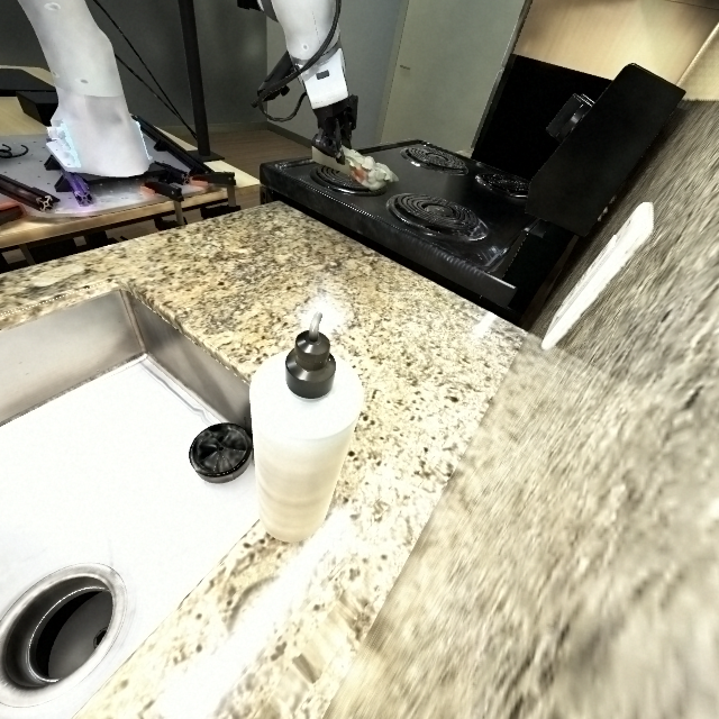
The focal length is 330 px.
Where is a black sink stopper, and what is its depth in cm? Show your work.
Location: (231, 465)
Edges: (188, 453), (251, 453)
Span in pixels = 251 - 188 = 63 px
Real span ≈ 8.2 cm
Distance = focal length × real span / span in pixels = 330 × 8.2 / 63 = 43.0 cm
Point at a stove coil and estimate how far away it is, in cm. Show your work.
Location: (436, 208)
Edges: (397, 198), (478, 225)
Span in pixels = √((478 - 397)² + (225 - 198)²) = 85 px
Real span ≈ 18.3 cm
Distance = focal length × real span / span in pixels = 330 × 18.3 / 85 = 71.0 cm
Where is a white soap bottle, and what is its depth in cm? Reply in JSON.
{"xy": [306, 436], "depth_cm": 16.0}
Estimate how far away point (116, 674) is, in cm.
21.2
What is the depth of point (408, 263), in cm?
65.4
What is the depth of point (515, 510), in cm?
12.5
